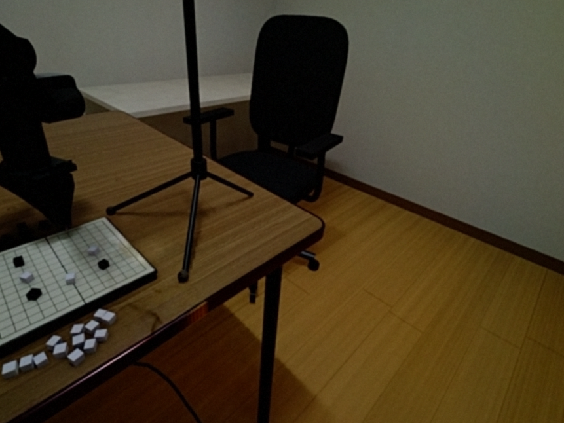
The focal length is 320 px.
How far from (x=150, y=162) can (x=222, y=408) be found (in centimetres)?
80.3

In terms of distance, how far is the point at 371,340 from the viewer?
51.44 inches

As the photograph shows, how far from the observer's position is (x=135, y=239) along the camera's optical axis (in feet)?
1.767

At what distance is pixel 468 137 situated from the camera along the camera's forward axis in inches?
70.88

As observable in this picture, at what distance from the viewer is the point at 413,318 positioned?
1.416 meters

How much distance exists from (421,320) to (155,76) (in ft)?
6.388

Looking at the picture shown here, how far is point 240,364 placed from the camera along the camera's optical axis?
117.4 cm

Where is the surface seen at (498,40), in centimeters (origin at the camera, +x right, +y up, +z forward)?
(105.8, 84.0, 155.6)

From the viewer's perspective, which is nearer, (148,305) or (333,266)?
(148,305)

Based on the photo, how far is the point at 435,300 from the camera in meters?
1.517

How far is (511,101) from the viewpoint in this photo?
1.613 metres

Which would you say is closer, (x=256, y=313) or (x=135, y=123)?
(x=135, y=123)

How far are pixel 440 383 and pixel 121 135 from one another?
1371 millimetres

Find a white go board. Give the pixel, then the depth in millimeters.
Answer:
(2, 283), 416 millimeters

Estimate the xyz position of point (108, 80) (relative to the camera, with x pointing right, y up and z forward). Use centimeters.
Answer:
(-97.4, 73.9, 170.4)

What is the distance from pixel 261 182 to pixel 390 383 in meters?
0.882

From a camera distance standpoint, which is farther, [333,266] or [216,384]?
[333,266]

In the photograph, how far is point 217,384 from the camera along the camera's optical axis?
3.633 feet
